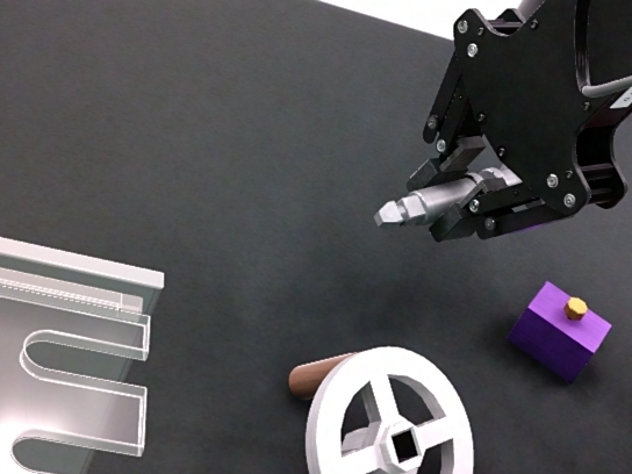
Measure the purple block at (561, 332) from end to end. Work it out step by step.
Real span ≈ 3.4 cm
Endpoints: (527, 308), (593, 354)
Apparent span = √((593 − 527)² + (354 − 308)²) = 80 px
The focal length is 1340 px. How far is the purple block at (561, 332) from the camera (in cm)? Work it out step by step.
Distance = focal length × real span / apparent span = 1340 × 3.4 / 80 = 57.0 cm
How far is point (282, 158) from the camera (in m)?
0.608
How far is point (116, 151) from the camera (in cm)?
56.7
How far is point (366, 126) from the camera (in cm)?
65.1
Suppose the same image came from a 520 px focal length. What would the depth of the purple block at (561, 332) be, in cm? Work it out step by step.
Distance = focal length × real span / apparent span = 520 × 3.4 / 80 = 22.1 cm
